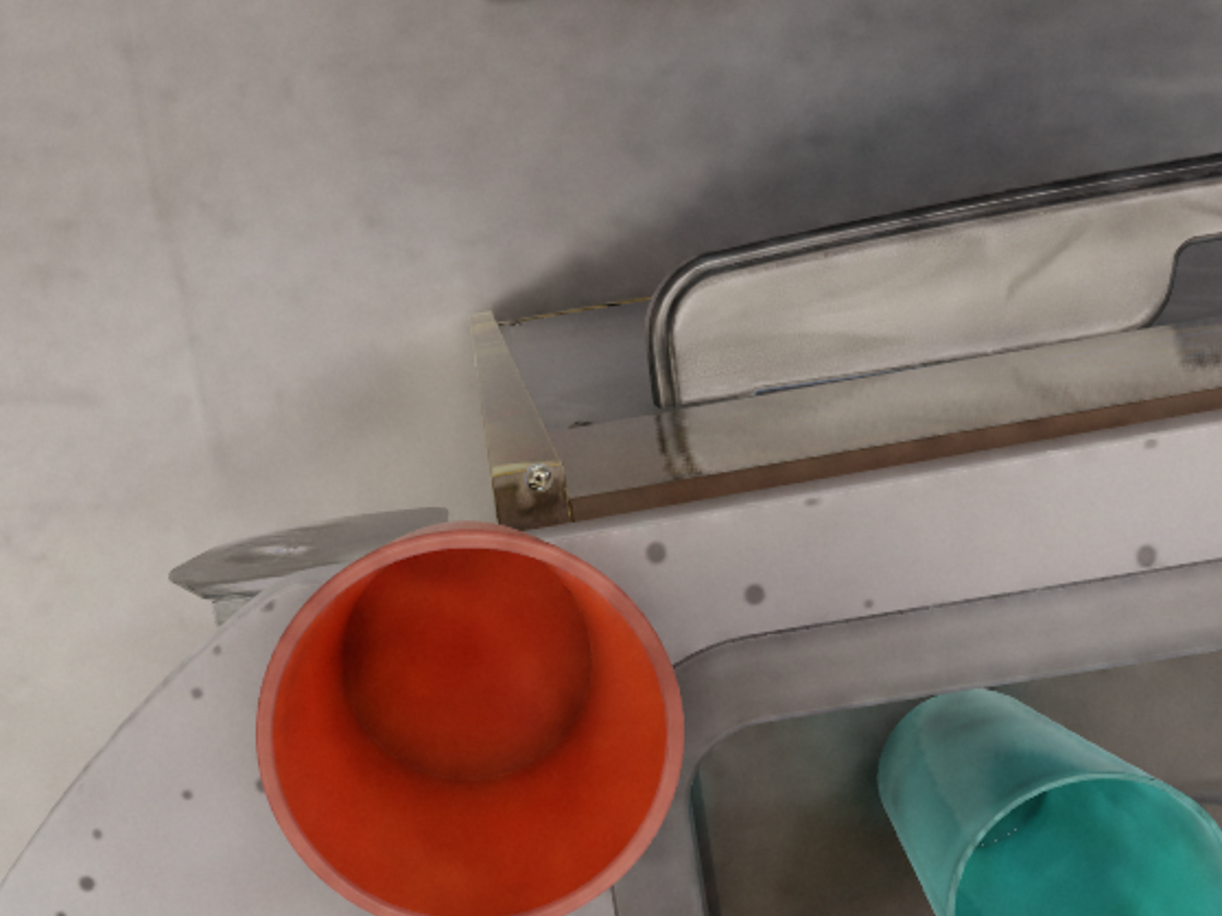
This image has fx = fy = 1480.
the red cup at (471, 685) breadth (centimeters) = 5.8
